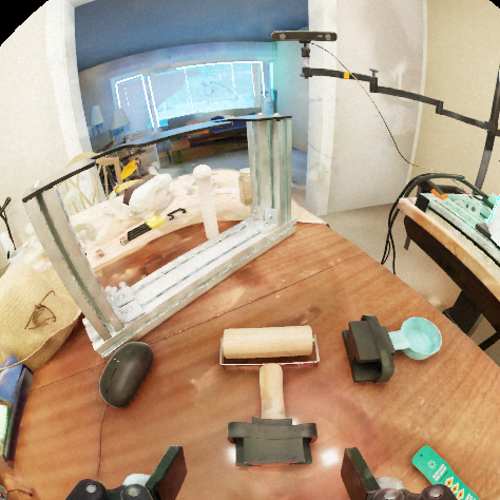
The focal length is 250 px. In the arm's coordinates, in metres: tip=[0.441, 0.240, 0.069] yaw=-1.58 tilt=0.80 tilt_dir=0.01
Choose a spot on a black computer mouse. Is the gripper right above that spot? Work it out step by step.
Black computer mouse: at (132, 376)
Going straight down, the gripper lands at: (269, 467)
Offset right in the image: about -0.180 m
Offset up in the image: about 0.096 m
Image right, in the arm's axes = (cos(yaw), sin(yaw)) = (cos(-1.58), sin(-1.58)) = (-0.009, -1.000)
Image up, in the arm's axes = (-sin(yaw), cos(yaw)) = (1.000, -0.009)
Move = offset right * image right + offset up * image up = -0.180 * (-0.009, -1.000) + 0.096 * (1.000, -0.009) = (0.098, 0.179) m
Goal = tip + move = (0.441, 0.240) + (0.098, 0.179) = (0.539, 0.419) m
Distance to move = sqrt(0.098^2 + 0.179^2) = 0.204 m
Lined up (within 0.02 m)? 0.204 >= 0.02, so no
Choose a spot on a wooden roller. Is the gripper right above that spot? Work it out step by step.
Wooden roller: at (284, 445)
Going straight down, the gripper lands at: (269, 467)
Offset right in the image: about 0.016 m
Offset up in the image: about 0.019 m
Image right, in the arm's axes = (cos(yaw), sin(yaw)) = (cos(-1.58), sin(-1.58)) = (-0.009, -1.000)
Image up, in the arm's axes = (-sin(yaw), cos(yaw)) = (1.000, -0.009)
Move = offset right * image right + offset up * image up = 0.016 * (-0.009, -1.000) + 0.019 * (1.000, -0.009) = (0.019, -0.016) m
Goal = tip + move = (0.441, 0.240) + (0.019, -0.016) = (0.460, 0.224) m
Distance to move = sqrt(0.019^2 + (-0.016)^2) = 0.025 m
Lined up (within 0.02 m)? 0.025 >= 0.02, so no
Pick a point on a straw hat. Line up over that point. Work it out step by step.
Straw hat: at (13, 312)
Going straight down, the gripper lands at: (269, 467)
Offset right in the image: about -0.414 m
Offset up in the image: about 0.122 m
Image right, in the arm's axes = (cos(yaw), sin(yaw)) = (cos(-1.58), sin(-1.58)) = (-0.009, -1.000)
Image up, in the arm's axes = (-sin(yaw), cos(yaw)) = (1.000, -0.009)
Move = offset right * image right + offset up * image up = -0.414 * (-0.009, -1.000) + 0.122 * (1.000, -0.009) = (0.126, 0.413) m
Goal = tip + move = (0.441, 0.240) + (0.126, 0.413) = (0.567, 0.653) m
Distance to move = sqrt(0.126^2 + 0.413^2) = 0.432 m
Lined up before moving (within 0.02 m)? 0.432 >= 0.02, so no
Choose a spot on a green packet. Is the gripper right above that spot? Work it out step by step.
Green packet: at (430, 459)
Going straight down, the gripper lands at: (269, 467)
Offset right in the image: about 0.192 m
Offset up in the image: about -0.023 m (measured parallel to the ground, though from here the point appears above the landing spot)
Image right, in the arm's axes = (cos(yaw), sin(yaw)) = (cos(-1.58), sin(-1.58)) = (-0.009, -1.000)
Image up, in the arm's axes = (-sin(yaw), cos(yaw)) = (1.000, -0.009)
Move = offset right * image right + offset up * image up = 0.192 * (-0.009, -1.000) + (-0.023) * (1.000, -0.009) = (-0.025, -0.192) m
Goal = tip + move = (0.441, 0.240) + (-0.025, -0.192) = (0.416, 0.048) m
Distance to move = sqrt((-0.025)^2 + (-0.192)^2) = 0.194 m
Lined up (within 0.02 m)? 0.194 >= 0.02, so no
